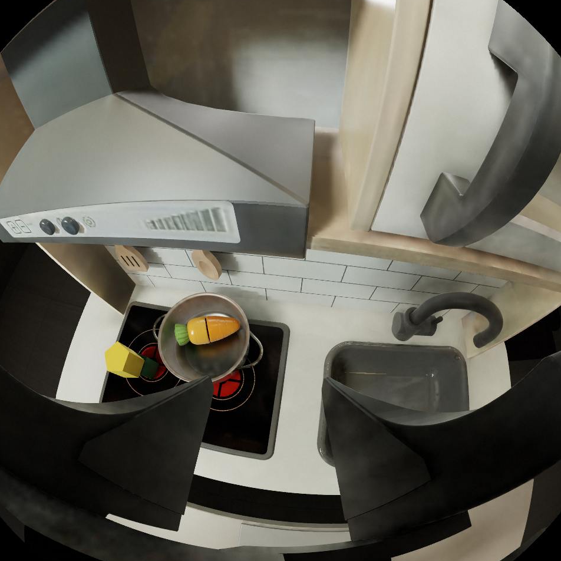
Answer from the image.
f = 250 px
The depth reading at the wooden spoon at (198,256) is 0.263 m.
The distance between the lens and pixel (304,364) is 0.329 m.
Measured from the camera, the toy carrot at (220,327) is 0.321 m away.
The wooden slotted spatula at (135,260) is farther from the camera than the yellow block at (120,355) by 0.038 m.
